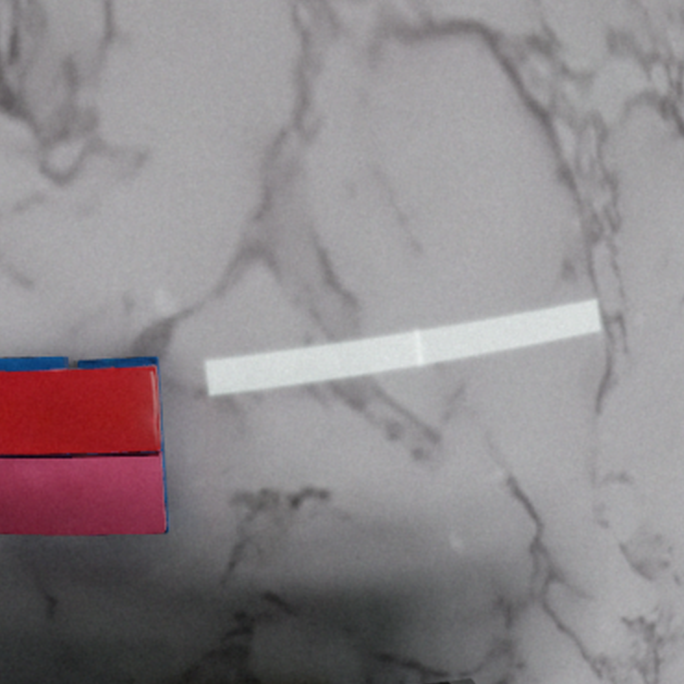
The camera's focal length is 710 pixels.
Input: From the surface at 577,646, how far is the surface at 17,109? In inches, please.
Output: 8.5 inches
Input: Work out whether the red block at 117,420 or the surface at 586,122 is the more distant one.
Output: the surface at 586,122
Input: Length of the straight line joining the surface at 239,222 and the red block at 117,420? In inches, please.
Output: 2.2 inches
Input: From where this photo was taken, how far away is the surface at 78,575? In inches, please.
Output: 6.5 inches
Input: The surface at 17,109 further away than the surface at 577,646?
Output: nope
